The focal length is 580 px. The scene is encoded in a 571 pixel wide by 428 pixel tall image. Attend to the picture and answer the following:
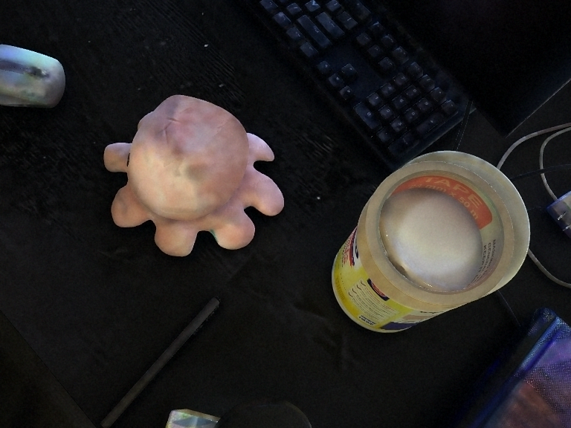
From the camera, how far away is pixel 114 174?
611 millimetres

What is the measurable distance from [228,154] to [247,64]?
7.05 inches

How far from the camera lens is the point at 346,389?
0.566 m

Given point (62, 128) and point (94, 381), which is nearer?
point (94, 381)

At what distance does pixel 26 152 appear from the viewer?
609 mm

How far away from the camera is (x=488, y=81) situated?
54.6 cm

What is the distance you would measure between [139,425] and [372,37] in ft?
1.541

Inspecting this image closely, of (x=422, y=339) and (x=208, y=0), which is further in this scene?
(x=208, y=0)

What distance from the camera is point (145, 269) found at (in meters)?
0.583

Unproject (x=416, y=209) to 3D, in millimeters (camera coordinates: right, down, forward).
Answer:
(91, -3, 406)

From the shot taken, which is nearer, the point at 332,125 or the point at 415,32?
the point at 415,32

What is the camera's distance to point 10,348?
1.230 metres

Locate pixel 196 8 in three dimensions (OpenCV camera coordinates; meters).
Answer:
(-0.104, -0.241, 0.684)

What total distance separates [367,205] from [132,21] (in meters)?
0.428

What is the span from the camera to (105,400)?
1.777 ft

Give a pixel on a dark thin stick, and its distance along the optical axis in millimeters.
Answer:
[120,405], 533 millimeters

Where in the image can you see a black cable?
(565,166)

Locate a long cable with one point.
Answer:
(545, 130)

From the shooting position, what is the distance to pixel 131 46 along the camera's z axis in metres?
0.660

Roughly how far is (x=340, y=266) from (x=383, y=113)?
185 mm
